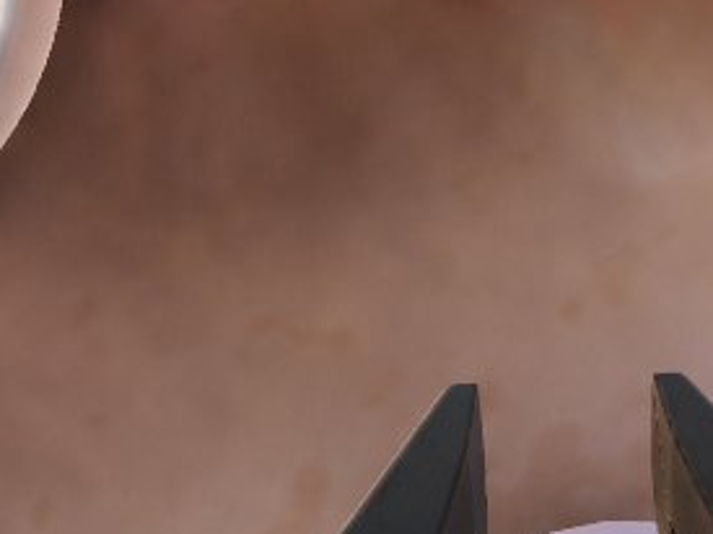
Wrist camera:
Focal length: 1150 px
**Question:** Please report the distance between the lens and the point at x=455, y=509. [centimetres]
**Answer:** Somewhere near 8.9 cm.

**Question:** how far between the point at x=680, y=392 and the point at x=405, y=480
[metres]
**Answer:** Approximately 0.029 m.

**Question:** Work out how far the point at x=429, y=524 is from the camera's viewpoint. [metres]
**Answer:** Maybe 0.083 m.

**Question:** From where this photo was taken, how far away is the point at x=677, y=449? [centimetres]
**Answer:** It's about 9.2 cm away.

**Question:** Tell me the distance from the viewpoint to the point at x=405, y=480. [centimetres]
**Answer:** Roughly 9.1 cm from the viewpoint.

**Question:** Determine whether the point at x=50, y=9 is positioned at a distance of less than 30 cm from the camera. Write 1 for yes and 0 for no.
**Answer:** 1

